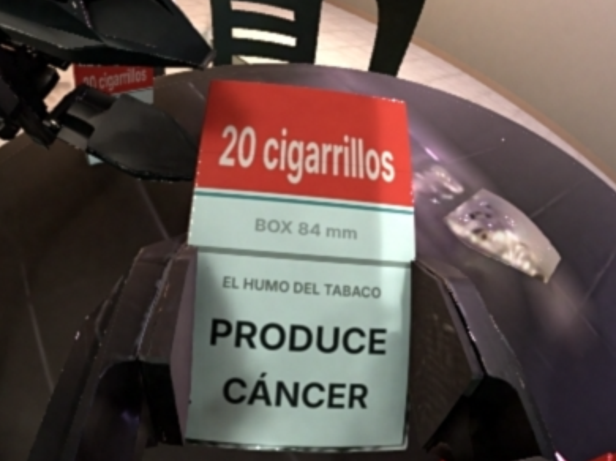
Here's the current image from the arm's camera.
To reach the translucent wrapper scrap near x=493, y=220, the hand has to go right.
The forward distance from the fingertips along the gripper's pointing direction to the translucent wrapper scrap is 17.7 cm.
